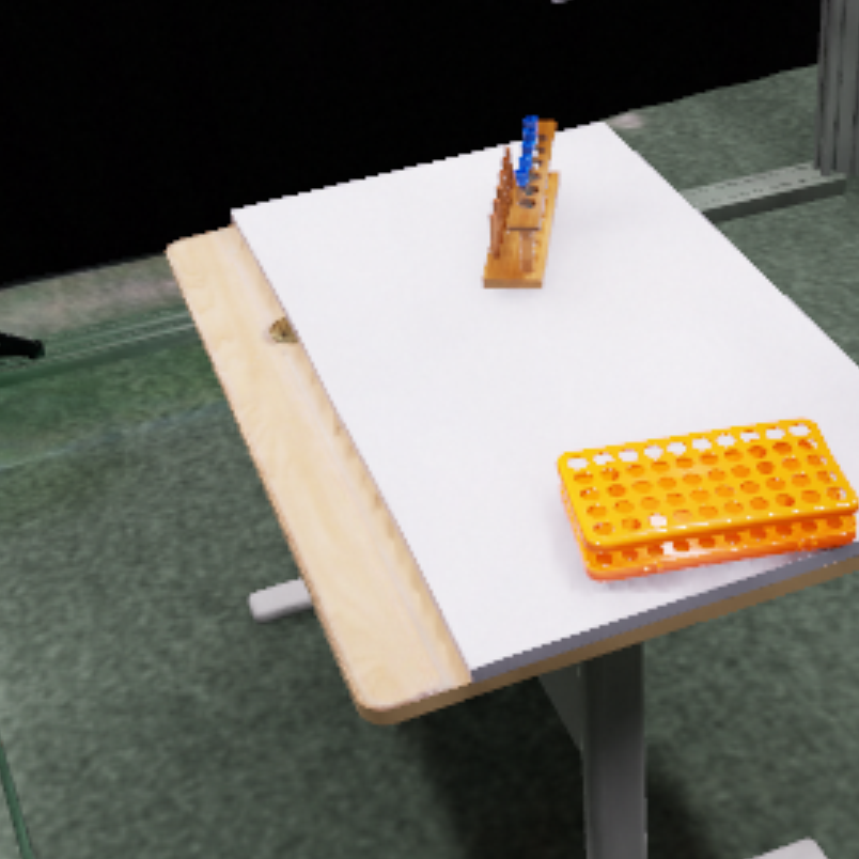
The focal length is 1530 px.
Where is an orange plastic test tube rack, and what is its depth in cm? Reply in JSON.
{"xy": [793, 479], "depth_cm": 135.9}
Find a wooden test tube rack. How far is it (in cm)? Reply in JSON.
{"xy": [508, 241], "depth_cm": 174.3}
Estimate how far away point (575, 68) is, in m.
3.13
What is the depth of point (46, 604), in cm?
217.8
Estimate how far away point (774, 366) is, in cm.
151.9
